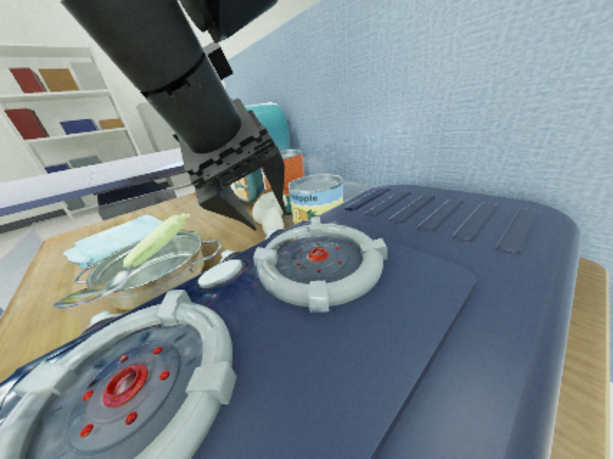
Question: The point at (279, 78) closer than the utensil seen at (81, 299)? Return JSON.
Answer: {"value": false}

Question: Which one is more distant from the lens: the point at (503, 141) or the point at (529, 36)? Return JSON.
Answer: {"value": "point at (503, 141)"}

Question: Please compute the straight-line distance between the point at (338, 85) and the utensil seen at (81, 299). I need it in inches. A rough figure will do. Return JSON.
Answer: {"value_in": 14}

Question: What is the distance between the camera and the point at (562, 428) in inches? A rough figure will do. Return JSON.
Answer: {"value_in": 4}

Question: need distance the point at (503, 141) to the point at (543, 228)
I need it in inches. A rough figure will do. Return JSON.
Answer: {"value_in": 4}

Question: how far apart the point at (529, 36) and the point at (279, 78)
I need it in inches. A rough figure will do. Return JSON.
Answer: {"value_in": 12}

